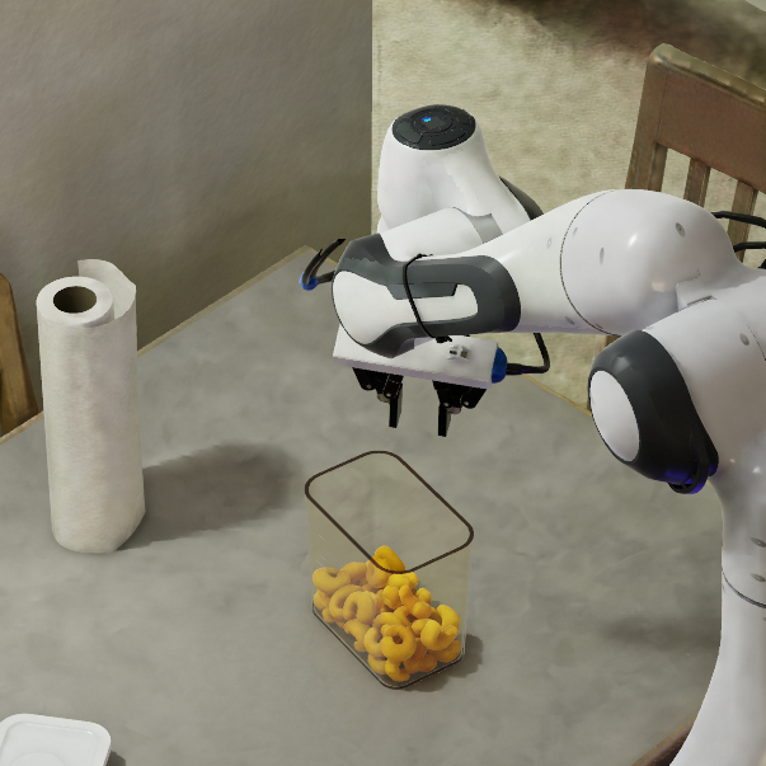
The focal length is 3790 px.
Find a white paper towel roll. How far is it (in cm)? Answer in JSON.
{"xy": [83, 468], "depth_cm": 355.7}
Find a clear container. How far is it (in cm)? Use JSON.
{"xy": [432, 605], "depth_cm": 342.5}
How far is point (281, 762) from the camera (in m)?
3.411
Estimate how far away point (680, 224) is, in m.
2.752
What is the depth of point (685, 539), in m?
3.631
